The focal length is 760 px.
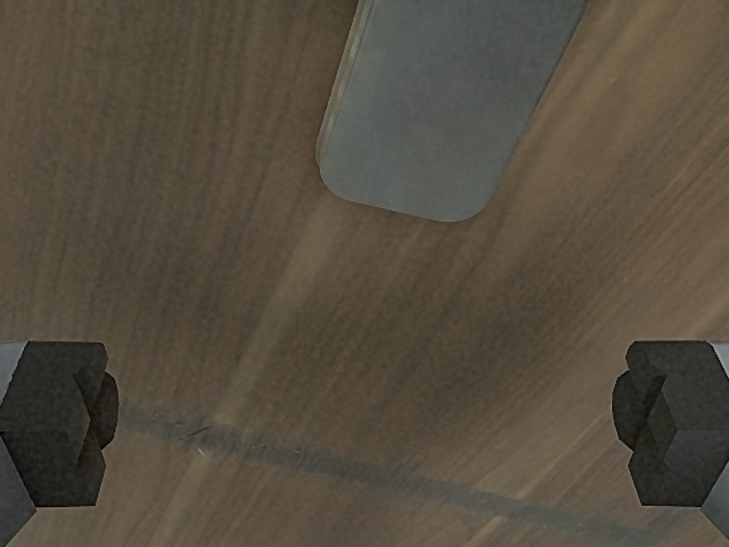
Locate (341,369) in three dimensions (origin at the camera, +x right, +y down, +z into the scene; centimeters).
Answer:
(-1.1, 4.4, 35.4)

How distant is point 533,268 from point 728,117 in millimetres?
90

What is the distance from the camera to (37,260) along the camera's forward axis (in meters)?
0.31

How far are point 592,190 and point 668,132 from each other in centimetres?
3.3

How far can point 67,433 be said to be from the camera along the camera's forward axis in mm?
94

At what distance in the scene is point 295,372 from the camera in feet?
1.16

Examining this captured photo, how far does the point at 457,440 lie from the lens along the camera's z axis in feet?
1.29

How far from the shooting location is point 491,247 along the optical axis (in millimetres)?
305

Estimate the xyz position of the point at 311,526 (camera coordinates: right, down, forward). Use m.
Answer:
(-0.032, 0.147, 0.448)

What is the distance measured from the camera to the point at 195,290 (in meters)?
0.32

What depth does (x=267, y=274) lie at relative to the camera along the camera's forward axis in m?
0.31

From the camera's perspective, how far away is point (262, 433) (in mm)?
387

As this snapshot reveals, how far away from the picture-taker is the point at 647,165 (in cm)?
27.9

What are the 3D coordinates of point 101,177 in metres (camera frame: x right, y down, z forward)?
(-0.098, -0.036, 0.279)

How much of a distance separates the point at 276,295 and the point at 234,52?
0.365 ft

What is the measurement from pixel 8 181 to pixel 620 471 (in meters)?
0.33
